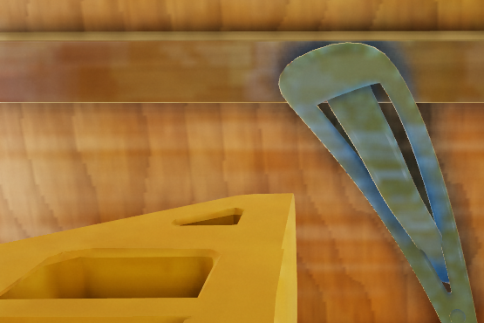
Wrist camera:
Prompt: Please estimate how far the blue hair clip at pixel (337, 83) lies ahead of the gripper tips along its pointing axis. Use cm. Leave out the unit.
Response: 2.2

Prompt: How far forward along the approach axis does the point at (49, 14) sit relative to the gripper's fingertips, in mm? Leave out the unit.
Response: 29

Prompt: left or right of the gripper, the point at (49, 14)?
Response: left

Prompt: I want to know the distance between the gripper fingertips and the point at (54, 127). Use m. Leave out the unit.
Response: 0.052

